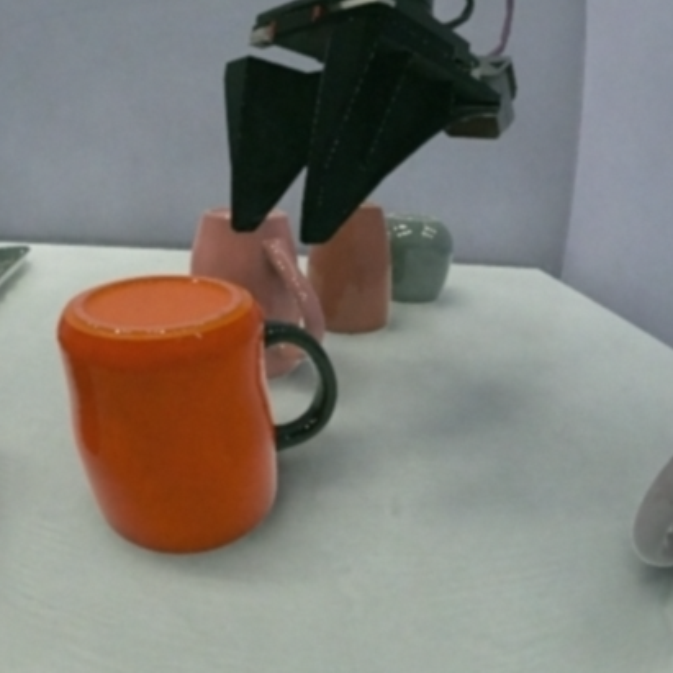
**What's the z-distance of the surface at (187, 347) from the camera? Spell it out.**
one hundred twenty-seven millimetres

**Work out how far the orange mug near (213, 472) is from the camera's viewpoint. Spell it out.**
one hundred forty-two millimetres

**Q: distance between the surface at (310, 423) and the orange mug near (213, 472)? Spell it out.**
sixty-eight millimetres

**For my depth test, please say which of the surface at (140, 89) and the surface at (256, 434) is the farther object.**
the surface at (140, 89)

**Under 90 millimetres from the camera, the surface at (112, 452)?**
no

